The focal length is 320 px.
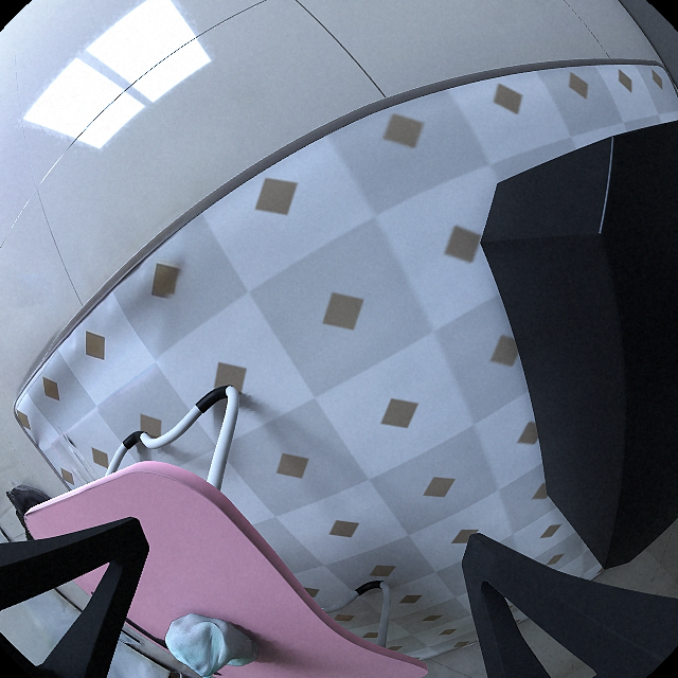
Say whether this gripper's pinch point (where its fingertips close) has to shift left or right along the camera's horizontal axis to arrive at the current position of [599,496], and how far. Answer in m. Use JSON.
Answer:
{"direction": "right", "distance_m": 0.335}

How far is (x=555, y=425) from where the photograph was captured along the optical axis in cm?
34.7

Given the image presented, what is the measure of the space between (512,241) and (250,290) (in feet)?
1.06

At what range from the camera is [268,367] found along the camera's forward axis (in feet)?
1.43

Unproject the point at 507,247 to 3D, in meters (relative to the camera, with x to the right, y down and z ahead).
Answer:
(0.181, -0.098, 0.295)

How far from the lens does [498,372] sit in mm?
441

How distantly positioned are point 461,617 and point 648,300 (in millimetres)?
974

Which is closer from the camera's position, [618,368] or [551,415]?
[618,368]

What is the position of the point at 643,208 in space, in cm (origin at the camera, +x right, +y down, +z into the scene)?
(23.7, -10.2, 14.8)

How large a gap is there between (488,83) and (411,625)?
48.89 inches

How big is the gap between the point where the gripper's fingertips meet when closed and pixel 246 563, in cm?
18.8

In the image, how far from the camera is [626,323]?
169 mm

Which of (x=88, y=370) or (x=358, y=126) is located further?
(x=88, y=370)

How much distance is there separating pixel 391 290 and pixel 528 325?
0.18 meters

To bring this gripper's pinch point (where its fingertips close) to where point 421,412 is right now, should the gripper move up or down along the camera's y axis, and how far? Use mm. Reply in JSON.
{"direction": "down", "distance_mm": 49}

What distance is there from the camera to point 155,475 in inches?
7.21

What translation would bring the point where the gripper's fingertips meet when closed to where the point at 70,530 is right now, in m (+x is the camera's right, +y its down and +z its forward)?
(-0.283, 0.148, 0.136)

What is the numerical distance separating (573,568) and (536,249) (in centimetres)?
103.2

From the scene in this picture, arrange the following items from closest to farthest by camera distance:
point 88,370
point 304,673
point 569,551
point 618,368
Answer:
point 618,368 → point 304,673 → point 88,370 → point 569,551

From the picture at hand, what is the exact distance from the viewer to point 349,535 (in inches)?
20.30

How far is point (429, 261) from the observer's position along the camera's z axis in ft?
1.32

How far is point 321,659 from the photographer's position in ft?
0.86

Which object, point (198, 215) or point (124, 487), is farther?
point (198, 215)

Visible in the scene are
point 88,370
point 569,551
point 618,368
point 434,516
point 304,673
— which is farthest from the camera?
point 569,551

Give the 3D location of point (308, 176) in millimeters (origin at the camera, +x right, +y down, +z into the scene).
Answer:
(-38, -207, 363)

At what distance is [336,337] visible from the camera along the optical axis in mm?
427

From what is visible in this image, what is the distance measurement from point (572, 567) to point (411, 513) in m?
0.71
